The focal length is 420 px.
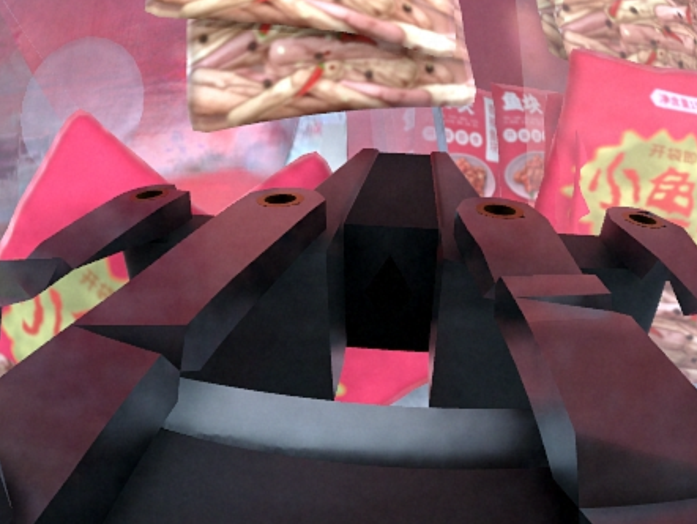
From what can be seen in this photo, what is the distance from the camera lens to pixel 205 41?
0.293ft

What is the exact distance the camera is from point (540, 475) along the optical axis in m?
0.020

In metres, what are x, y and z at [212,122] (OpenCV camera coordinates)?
(-0.033, -0.033, 0.094)

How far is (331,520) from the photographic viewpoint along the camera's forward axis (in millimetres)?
19

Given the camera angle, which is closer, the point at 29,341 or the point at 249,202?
the point at 249,202

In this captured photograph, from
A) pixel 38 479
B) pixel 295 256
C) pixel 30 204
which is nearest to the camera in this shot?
pixel 38 479

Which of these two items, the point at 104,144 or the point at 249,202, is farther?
the point at 104,144

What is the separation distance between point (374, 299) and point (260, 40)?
0.069 metres

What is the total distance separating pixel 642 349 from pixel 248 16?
97mm

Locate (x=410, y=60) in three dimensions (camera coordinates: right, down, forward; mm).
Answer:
(15, -52, 99)

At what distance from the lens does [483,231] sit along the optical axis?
41mm

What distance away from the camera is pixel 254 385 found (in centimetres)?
5.8

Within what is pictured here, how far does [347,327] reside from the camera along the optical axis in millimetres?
67

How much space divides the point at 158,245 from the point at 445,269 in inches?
1.41

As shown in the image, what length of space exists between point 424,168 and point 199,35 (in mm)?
65

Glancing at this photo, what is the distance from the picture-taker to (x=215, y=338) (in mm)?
30

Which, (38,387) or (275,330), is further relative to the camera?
(275,330)

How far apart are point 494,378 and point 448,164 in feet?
0.175

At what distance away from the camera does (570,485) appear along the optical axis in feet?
0.055

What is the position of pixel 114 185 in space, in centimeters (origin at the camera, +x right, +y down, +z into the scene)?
(-5.8, -1.7, 9.2)

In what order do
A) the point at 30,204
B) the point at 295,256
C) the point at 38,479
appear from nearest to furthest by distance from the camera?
the point at 38,479 < the point at 295,256 < the point at 30,204

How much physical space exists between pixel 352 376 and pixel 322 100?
75 millimetres

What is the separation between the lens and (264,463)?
0.022 m
